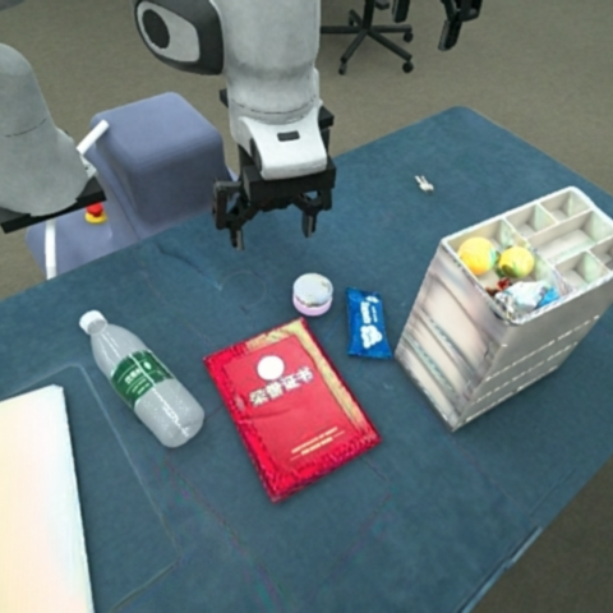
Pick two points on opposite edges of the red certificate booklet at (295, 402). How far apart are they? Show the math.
Real size ≈ 15.8 cm
Edges: (238, 431), (343, 379)
Size in pixels = sqrt((343 - 238)^2 + (431 - 379)^2) = 117 px
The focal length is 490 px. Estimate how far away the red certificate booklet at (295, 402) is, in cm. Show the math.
Depth = focal length * real size / size in pixels = 490 * 15.8 / 117 = 66.2 cm
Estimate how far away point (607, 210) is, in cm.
96.8
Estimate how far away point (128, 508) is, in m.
0.57
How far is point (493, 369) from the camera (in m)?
0.54
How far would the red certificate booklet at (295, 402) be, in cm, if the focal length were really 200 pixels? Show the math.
Depth = focal length * real size / size in pixels = 200 * 15.8 / 117 = 27.0 cm
